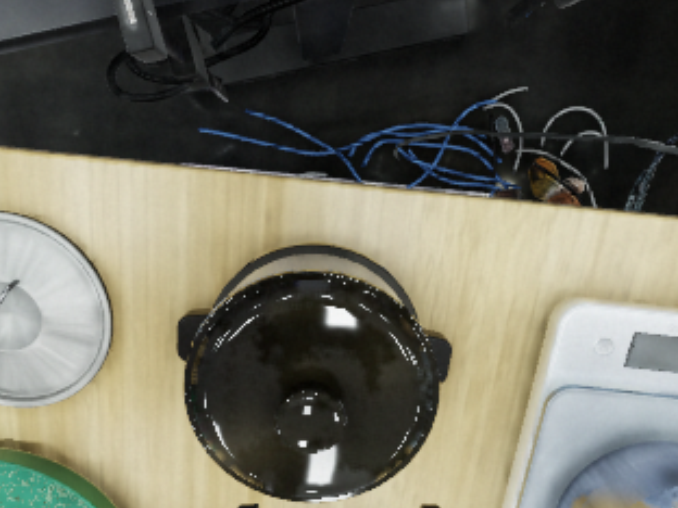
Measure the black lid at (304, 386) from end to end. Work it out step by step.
Actual size ≈ 12.2 cm
Edges: (183, 386), (440, 386)
Apparent size = 440 − 183 = 257 px
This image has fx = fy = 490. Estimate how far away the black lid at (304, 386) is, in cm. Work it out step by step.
Distance = focal length × actual size / apparent size = 490 × 12.2 / 257 = 23.3 cm
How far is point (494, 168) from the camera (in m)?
1.020
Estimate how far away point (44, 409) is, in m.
0.310
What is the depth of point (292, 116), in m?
1.015
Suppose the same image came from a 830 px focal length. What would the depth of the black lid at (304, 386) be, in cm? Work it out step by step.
Distance = focal length × actual size / apparent size = 830 × 12.2 / 257 = 39.4 cm
